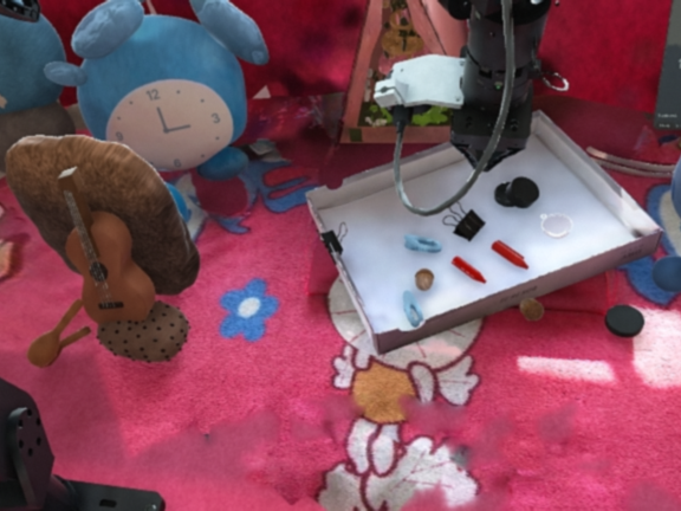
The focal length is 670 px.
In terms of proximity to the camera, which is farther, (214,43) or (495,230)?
(214,43)

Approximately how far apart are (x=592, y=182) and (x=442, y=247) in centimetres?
17.6

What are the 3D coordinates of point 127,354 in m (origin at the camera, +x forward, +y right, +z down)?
(0.633, -0.205, 0.095)

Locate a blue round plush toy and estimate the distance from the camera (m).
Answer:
[190,66], 0.719 m

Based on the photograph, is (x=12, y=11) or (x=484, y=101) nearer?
(x=12, y=11)

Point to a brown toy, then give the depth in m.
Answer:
(92, 180), 0.565 m

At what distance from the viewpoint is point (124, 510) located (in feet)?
1.718

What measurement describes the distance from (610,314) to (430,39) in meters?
0.326

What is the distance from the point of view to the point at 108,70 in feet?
2.312

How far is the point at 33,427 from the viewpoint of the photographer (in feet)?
1.532

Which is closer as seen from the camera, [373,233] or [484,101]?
[484,101]

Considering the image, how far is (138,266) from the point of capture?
25.29 inches

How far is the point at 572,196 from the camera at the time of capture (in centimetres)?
71.3

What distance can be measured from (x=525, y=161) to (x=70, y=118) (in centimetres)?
54.8

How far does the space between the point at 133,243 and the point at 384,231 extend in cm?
26.2

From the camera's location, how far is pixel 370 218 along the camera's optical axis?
733 mm

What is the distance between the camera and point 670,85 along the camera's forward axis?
29.27 inches

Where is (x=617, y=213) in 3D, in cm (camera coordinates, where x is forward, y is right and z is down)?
(69.0, 28.0, -4.2)

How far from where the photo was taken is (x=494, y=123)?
0.583 m
